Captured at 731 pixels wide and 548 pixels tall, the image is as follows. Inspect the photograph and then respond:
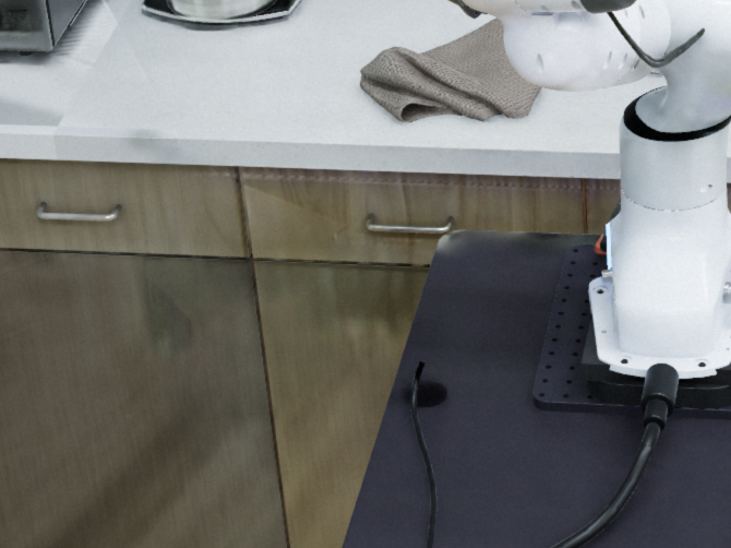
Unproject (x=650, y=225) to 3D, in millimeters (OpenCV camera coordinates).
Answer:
(295, -50, 2731)

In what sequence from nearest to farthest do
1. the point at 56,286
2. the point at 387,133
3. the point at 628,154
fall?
the point at 628,154
the point at 387,133
the point at 56,286

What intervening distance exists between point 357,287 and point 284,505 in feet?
1.288

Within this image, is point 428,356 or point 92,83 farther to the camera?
point 92,83

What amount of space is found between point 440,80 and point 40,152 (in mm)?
505

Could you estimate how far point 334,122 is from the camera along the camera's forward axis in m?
3.237

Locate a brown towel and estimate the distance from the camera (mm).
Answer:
[455, 88], 3227 mm

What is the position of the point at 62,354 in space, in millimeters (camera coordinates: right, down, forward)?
(-400, 106, 3499)

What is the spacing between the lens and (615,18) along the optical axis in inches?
93.18

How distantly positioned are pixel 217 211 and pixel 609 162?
514 mm

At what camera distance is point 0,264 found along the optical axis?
3437 millimetres

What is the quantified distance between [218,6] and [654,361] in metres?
0.973

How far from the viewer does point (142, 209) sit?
3343 millimetres

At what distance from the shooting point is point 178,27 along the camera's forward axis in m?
3.484

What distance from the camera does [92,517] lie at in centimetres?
364.8

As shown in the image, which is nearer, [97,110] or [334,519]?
[97,110]

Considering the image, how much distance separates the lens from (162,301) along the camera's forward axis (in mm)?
3418

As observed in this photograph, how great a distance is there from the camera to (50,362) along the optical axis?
351.1 cm
